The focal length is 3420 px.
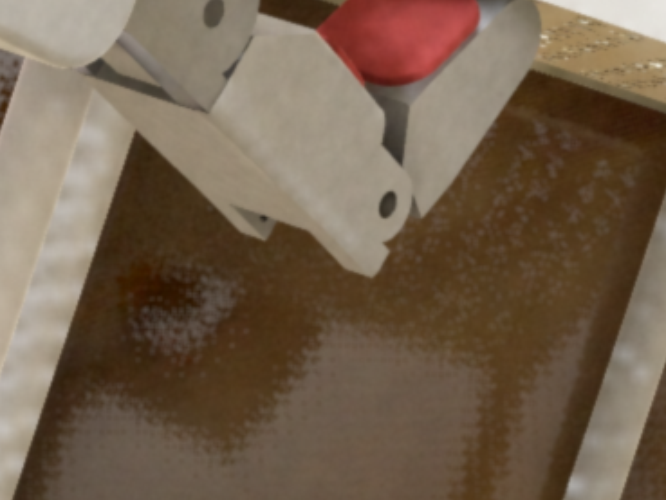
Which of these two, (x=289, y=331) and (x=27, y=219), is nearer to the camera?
(x=27, y=219)

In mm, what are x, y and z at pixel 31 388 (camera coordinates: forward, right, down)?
(1014, -89, 41)

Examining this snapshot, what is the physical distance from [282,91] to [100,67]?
0.035m

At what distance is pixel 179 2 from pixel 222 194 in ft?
0.259

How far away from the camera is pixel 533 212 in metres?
1.068

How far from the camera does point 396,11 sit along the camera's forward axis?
71.4 cm

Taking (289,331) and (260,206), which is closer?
(260,206)

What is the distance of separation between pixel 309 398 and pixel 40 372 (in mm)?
90

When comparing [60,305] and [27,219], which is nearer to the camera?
[27,219]

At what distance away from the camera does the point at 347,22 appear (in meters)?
0.715

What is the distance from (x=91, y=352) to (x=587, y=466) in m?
0.157

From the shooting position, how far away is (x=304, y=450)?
3.459ft

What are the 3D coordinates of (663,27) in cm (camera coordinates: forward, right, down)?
(71.0, 6.9, -4.6)

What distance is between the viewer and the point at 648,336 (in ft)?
3.337

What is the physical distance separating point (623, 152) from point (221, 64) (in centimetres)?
44.6

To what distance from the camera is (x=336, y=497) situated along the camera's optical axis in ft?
3.456

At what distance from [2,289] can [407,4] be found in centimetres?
10.3

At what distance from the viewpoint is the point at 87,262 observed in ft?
3.336

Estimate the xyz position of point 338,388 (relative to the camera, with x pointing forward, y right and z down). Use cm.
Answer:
(105.7, 0.2, 4.3)

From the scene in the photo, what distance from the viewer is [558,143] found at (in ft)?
3.512

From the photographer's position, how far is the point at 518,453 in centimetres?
105.9
